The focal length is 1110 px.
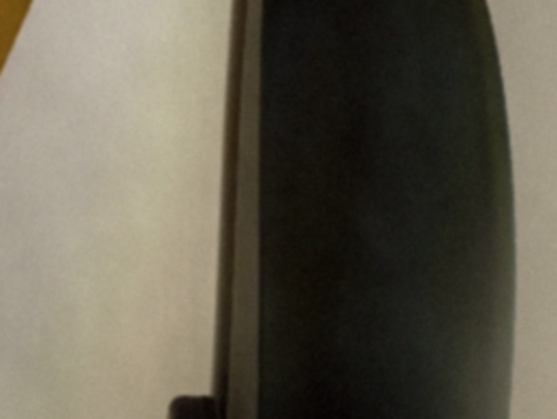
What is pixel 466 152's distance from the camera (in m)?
0.12

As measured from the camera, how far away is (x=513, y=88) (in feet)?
0.60

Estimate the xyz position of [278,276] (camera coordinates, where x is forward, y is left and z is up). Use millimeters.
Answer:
(119, 0, -7)

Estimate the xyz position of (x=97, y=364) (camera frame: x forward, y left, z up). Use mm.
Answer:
(186, 30, -26)

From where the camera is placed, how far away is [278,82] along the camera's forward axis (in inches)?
4.89

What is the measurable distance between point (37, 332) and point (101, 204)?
2.4 cm

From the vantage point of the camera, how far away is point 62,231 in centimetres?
18.1

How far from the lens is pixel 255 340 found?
4.86 inches

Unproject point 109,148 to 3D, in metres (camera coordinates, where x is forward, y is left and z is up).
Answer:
(0.179, 0.027, 0.010)

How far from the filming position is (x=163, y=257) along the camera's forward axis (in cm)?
18.3

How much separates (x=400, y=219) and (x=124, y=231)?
73mm

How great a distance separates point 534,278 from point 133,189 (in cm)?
6.8

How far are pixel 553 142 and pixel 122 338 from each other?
0.08m

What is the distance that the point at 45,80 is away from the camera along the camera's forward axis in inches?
6.91

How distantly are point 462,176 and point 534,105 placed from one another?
67 mm

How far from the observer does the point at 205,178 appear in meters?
0.18

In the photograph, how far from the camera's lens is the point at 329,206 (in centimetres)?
12.0

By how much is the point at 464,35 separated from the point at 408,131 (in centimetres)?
1.5
